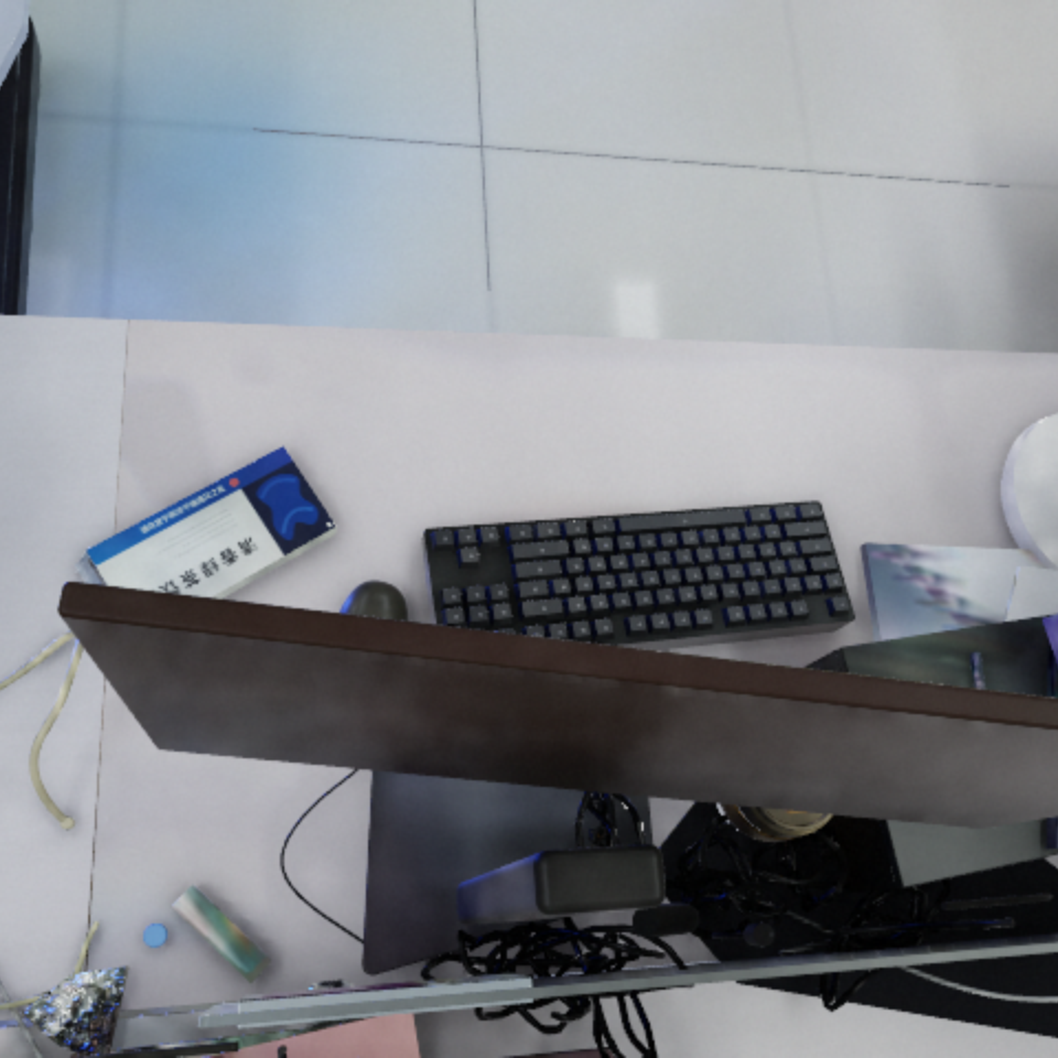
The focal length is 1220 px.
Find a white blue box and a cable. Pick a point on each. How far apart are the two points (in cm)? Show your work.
White blue box: pixel (203, 558), depth: about 102.3 cm
Cable: pixel (60, 699), depth: about 89.8 cm
Offset in the image plane: about 12.1 cm
Depth offset = 102.3 - 89.8 = 12.5 cm
Straight-line distance = sqrt(offset in the image plane^2 + depth offset^2) = sqrt(12.1^2 + 12.5^2) = 17.4 cm
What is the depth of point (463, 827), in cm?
101.3
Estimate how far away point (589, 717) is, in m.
0.562
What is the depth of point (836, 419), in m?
1.225
